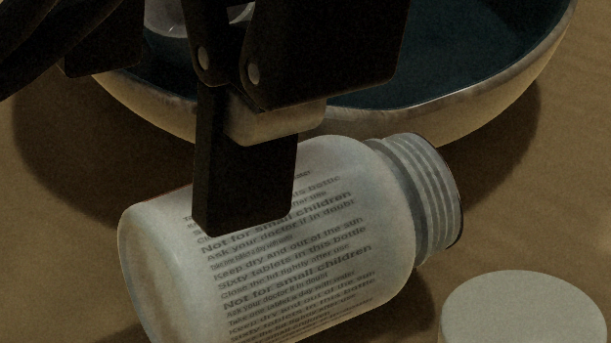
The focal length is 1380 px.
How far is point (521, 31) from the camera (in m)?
0.491
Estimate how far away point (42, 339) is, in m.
0.393
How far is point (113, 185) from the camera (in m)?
0.447
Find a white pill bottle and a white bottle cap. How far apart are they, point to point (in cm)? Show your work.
White pill bottle: pixel (243, 305), depth ≈ 34.9 cm
White bottle cap: pixel (545, 338), depth ≈ 36.0 cm
Difference across the image ≈ 7.9 cm
Depth difference = 36.0 - 34.9 = 1.1 cm
Distance = √(difference across the image² + depth difference²) = √(7.9² + 1.1²) = 8.0 cm
